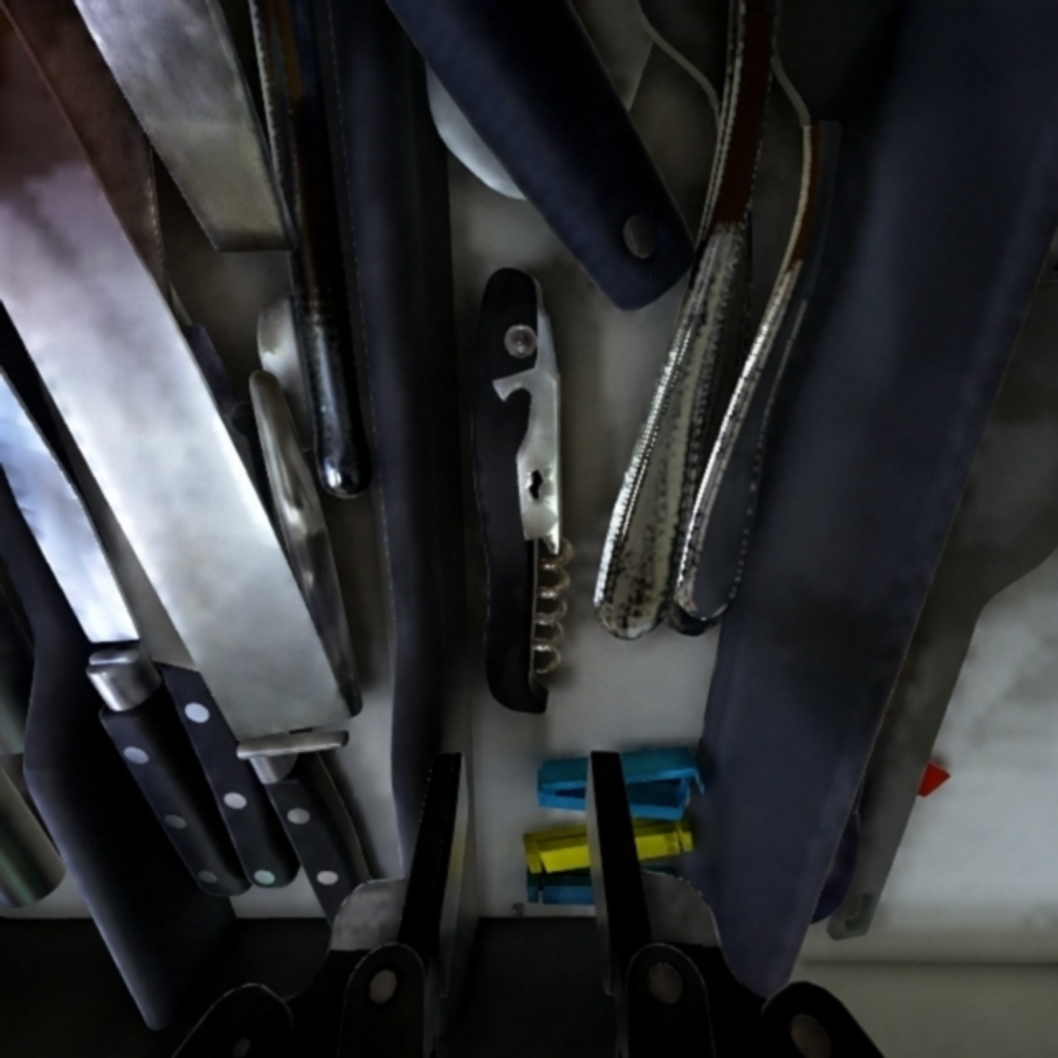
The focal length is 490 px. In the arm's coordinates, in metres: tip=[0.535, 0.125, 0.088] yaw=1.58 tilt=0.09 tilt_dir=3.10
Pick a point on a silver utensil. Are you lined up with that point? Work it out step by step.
Silver utensil: pixel (633, 614)
Spot straight below the gripper: (527, 674)
Offset right in the image ≈ 0.031 m
Offset up in the image ≈ 0.023 m
Image right, in the arm's axes = (cos(yaw), sin(yaw)) = (cos(1.58), sin(1.58)) = (-0.009, 1.000)
Image up, in the arm's axes = (-sin(yaw), cos(yaw)) = (-1.000, -0.009)
Move = offset right × image right + offset up × image up = 0.031 × (-0.009, 1.000) + 0.023 × (-1.000, -0.009) = (-0.023, 0.031) m
Target = tip + move = (0.535, 0.125) + (-0.023, 0.031) = (0.512, 0.156) m
Length of the move = √((-0.023)² + 0.031²) = 0.039 m
Lined up (within 0.02 m)? 0.039 ≥ 0.02, so no
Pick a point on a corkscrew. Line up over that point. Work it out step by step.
Corkscrew: pixel (523, 485)
Spot straight below the gripper: (527, 674)
Offset right in the image ≈ -0.001 m
Offset up in the image ≈ 0.063 m
Image right, in the arm's axes = (cos(yaw), sin(yaw)) = (cos(1.58), sin(1.58)) = (-0.009, 1.000)
Image up, in the arm's axes = (-sin(yaw), cos(yaw)) = (-1.000, -0.009)
Move = offset right × image right + offset up × image up = -0.001 × (-0.009, 1.000) + 0.063 × (-1.000, -0.009) = (-0.063, -0.002) m
Target = tip + move = (0.535, 0.125) + (-0.063, -0.002) = (0.472, 0.123) m
Length of the move = √((-0.063)² + (-0.002)²) = 0.063 m
Lined up before moving (within 0.02 m)? 0.063 ≥ 0.02, so no
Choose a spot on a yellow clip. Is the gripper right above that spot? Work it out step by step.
Yellow clip: pixel (567, 842)
Spot straight below the gripper: (527, 674)
Offset right in the image ≈ 0.015 m
Offset up in the image ≈ -0.084 m
Image right, in the arm's axes = (cos(yaw), sin(yaw)) = (cos(1.58), sin(1.58)) = (-0.009, 1.000)
Image up, in the arm's axes = (-sin(yaw), cos(yaw)) = (-1.000, -0.009)
Move = offset right × image right + offset up × image up = 0.015 × (-0.009, 1.000) + (-0.084) × (-1.000, -0.009) = (0.084, 0.016) m
Target = tip + move = (0.535, 0.125) + (0.084, 0.016) = (0.619, 0.141) m
Length of the move = √(0.084² + 0.016²) = 0.086 m
Lined up (within 0.02 m)? 0.086 ≥ 0.02, so no
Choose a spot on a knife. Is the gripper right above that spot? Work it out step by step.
Knife: pixel (169, 767)
Spot straight below the gripper: (527, 674)
Offset right in the image ≈ -0.115 m
Offset up in the image ≈ -0.031 m
Image right, in the arm's axes = (cos(yaw), sin(yaw)) = (cos(1.58), sin(1.58)) = (-0.009, 1.000)
Image up, in the arm's axes = (-sin(yaw), cos(yaw)) = (-1.000, -0.009)
Move = offset right × image right + offset up × image up = -0.115 × (-0.009, 1.000) + (-0.031) × (-1.000, -0.009) = (0.032, -0.115) m
Target = tip + move = (0.535, 0.125) + (0.032, -0.115) = (0.567, 0.010) m
Length of the move = √(0.032² + (-0.115)²) = 0.119 m
Lined up (within 0.02 m)? 0.119 ≥ 0.02, so no
